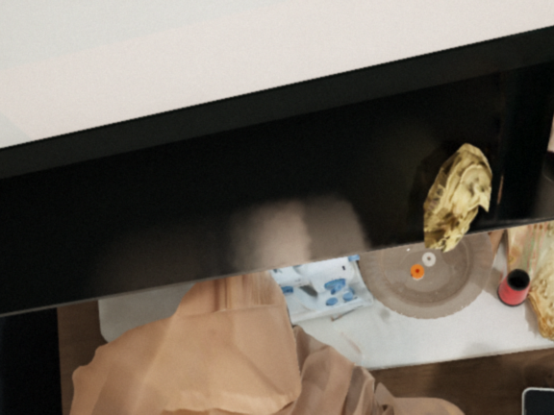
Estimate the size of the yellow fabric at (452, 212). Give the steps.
Actual size ~ 14.8 cm
Opposite edges: (434, 249), (482, 152)
Apparent size = sqrt((482 - 434)**2 + (249 - 152)**2) = 108 px
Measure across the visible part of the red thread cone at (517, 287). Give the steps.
Actual size ~ 4.1 cm
Opposite edges: (501, 282), (527, 291)
Apparent size = sqrt((527 - 501)**2 + (291 - 282)**2) = 28 px
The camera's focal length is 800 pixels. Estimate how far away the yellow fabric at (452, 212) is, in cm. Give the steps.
Distance = focal length * actual size / apparent size = 800 * 14.8 / 108 = 109.6 cm
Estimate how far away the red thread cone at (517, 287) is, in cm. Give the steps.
Distance = focal length * actual size / apparent size = 800 * 4.1 / 28 = 117.1 cm
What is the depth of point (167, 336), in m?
1.209
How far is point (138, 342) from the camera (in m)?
1.231
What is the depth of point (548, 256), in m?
1.265
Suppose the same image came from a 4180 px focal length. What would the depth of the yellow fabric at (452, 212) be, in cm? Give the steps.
Distance = focal length * actual size / apparent size = 4180 * 14.8 / 108 = 572.8 cm
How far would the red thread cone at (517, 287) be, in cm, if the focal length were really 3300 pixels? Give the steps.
Distance = focal length * actual size / apparent size = 3300 * 4.1 / 28 = 483.2 cm
